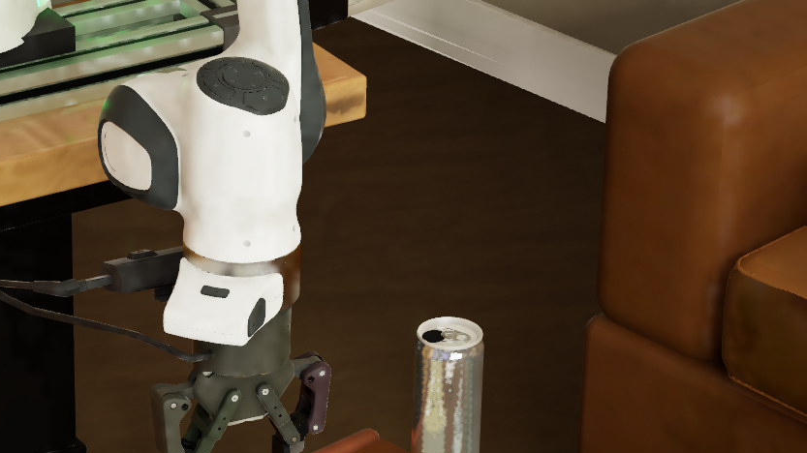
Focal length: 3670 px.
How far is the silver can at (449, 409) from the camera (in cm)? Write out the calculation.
Real size ~ 5.7 cm
Endpoints: (412, 408), (481, 411)
Size in pixels = sqrt((481 - 412)**2 + (411 - 408)**2) = 69 px
Distance = focal length * real size / size in pixels = 3670 * 5.7 / 69 = 303.2 cm
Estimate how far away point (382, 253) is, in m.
4.505
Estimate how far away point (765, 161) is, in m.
3.488
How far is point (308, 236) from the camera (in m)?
4.542
